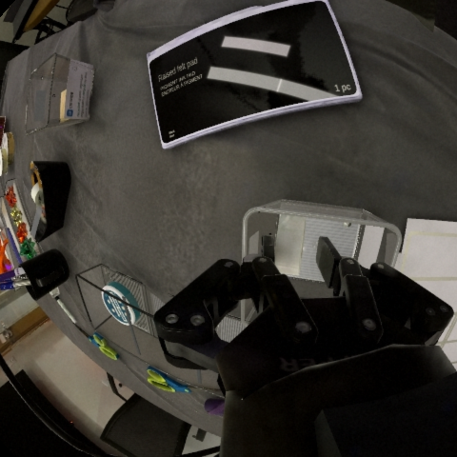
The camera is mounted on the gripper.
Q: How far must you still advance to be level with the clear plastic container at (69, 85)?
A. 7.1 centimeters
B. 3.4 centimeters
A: A. 7.1 centimeters
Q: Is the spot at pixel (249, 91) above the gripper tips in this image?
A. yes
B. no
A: A. yes
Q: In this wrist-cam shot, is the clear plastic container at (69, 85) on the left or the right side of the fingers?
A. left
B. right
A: A. left
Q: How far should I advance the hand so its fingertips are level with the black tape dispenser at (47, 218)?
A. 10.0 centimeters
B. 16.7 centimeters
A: A. 10.0 centimeters
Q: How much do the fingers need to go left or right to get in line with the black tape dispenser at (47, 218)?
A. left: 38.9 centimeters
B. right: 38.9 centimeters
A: A. left: 38.9 centimeters
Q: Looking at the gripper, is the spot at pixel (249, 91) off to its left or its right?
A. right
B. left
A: B. left
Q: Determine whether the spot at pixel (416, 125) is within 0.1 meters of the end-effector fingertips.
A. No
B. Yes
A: A. No
